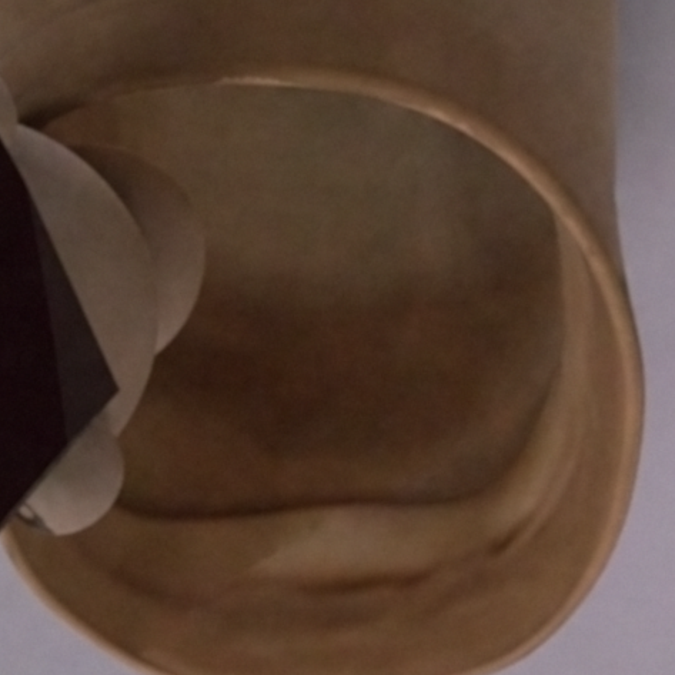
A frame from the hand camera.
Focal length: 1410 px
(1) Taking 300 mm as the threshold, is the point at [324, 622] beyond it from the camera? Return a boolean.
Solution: false
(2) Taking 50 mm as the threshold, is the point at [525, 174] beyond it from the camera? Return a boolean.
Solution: true
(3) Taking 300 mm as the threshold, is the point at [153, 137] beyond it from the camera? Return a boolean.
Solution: false
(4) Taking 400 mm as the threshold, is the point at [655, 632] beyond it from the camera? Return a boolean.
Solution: false
